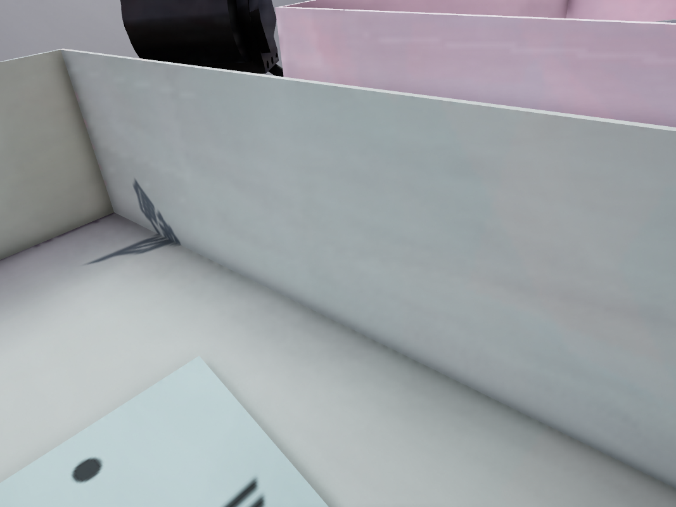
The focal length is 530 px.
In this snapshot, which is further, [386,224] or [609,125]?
[386,224]

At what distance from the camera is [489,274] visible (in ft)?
0.322

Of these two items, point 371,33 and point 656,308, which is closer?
point 656,308

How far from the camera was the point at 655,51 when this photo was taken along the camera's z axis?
0.311 ft

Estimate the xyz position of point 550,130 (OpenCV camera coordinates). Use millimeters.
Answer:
(31, -18, 79)

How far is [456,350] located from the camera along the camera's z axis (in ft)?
0.371

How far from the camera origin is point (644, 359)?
0.281 feet

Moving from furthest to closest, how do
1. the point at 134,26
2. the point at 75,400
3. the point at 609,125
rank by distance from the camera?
1. the point at 134,26
2. the point at 75,400
3. the point at 609,125

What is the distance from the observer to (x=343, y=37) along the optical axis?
0.139 m

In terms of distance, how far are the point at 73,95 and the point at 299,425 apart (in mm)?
143

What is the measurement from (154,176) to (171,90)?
3.7cm

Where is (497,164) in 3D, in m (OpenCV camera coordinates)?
(0.026, -0.015, 0.087)

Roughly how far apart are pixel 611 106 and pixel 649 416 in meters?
0.057

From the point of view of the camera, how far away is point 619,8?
0.232 metres

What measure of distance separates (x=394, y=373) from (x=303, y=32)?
0.096 metres

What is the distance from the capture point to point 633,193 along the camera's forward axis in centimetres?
7.5

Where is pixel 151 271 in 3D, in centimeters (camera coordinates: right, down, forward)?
(-5.9, 0.6, 16.6)

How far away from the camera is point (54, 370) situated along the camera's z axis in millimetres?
129

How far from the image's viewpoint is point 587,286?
0.284ft

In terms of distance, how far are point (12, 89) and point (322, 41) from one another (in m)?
0.103

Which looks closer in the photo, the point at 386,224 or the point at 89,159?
the point at 386,224

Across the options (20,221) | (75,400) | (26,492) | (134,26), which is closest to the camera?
(26,492)

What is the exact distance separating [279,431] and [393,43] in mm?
95
